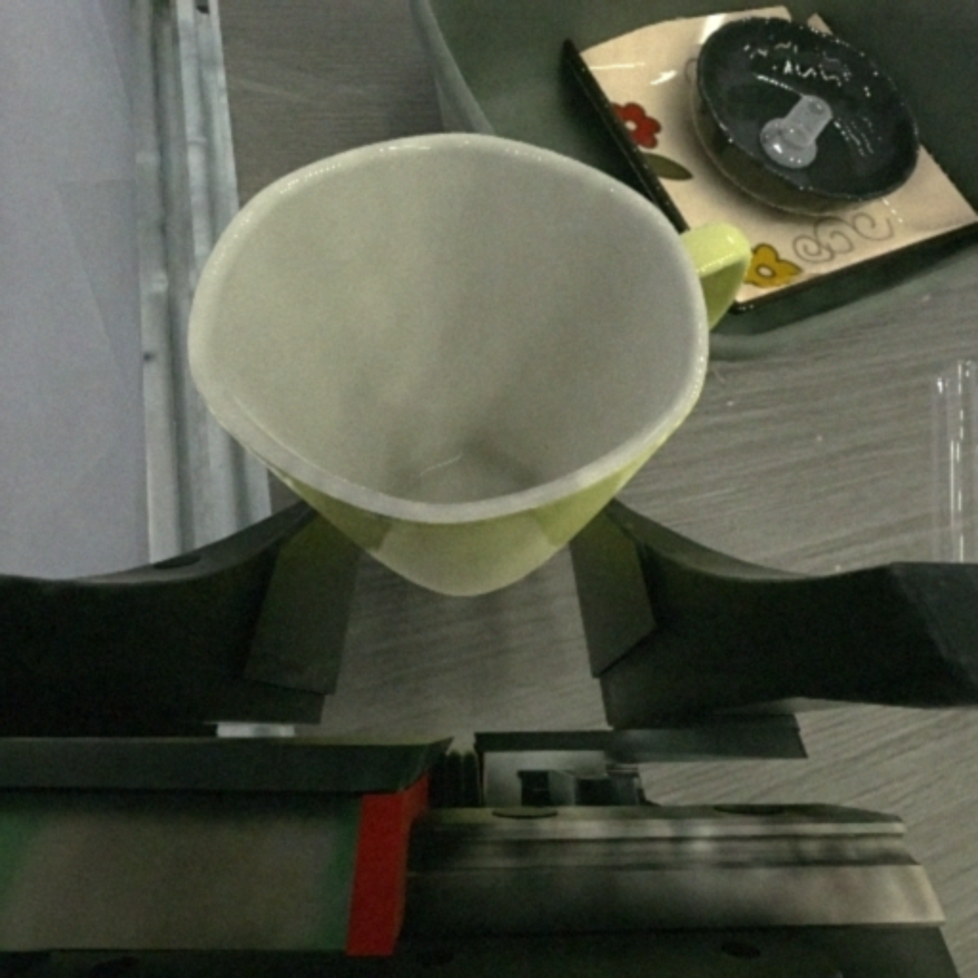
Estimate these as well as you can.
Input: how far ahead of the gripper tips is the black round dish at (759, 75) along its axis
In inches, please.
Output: 12.4 in along the approach axis.
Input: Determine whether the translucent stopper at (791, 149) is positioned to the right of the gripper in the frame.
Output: yes
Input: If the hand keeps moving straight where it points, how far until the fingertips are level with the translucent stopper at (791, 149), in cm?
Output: Roughly 24.4 cm ahead of the tips.
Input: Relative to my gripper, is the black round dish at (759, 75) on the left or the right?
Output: Confirmed: right.
